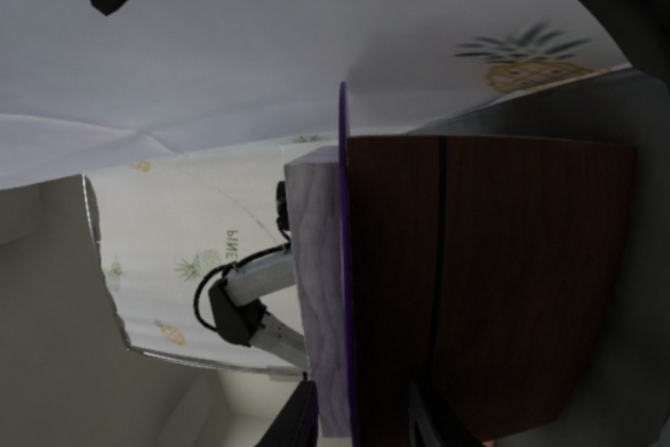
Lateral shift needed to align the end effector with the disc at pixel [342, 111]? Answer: 0.7 centimeters to the left.
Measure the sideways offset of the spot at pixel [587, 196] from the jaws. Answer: 7.3 centimeters to the right.
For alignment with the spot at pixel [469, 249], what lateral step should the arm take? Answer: 2.9 centimeters to the right.
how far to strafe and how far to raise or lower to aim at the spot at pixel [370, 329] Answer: 0.2 centimeters to the right, 2.3 centimeters up.
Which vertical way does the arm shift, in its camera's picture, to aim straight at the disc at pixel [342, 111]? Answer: Up.
